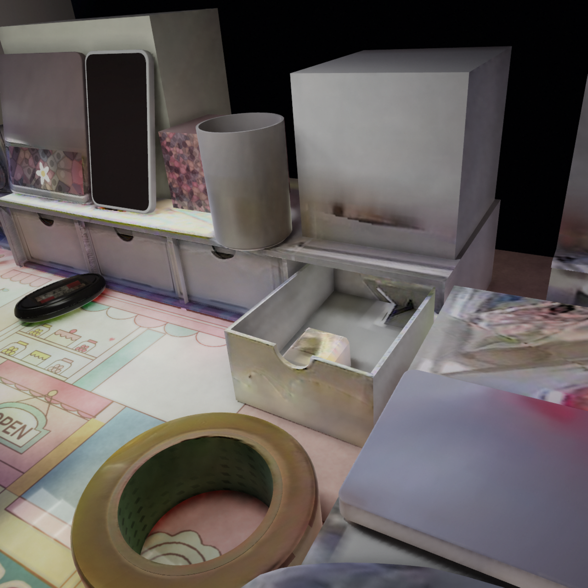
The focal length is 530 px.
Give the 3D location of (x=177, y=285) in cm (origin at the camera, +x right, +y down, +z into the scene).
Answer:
(-10.6, -0.8, 48.6)

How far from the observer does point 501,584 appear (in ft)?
0.574

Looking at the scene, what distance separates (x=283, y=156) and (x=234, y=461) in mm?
215

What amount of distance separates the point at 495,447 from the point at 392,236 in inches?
7.86

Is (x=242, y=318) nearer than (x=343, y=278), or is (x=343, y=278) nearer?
(x=242, y=318)

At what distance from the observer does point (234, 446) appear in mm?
288

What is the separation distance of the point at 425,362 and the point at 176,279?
273 millimetres

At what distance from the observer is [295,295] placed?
41.4 centimetres

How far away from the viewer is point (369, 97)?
345 millimetres

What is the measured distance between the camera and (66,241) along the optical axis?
552 millimetres

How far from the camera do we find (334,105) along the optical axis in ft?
1.179

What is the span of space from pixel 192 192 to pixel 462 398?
1.080 ft

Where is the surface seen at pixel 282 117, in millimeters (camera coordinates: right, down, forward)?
(-9, -129, 390)

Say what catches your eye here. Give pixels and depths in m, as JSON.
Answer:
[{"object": "white cup", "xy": [243, 150], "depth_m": 0.365}, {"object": "white box", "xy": [398, 144], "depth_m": 0.350}, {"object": "phone", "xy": [129, 139], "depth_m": 0.481}]

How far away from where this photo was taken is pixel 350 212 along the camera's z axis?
0.391m

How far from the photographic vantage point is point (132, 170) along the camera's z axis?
1.598 feet

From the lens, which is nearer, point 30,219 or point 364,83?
point 364,83

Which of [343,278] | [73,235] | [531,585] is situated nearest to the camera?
[531,585]
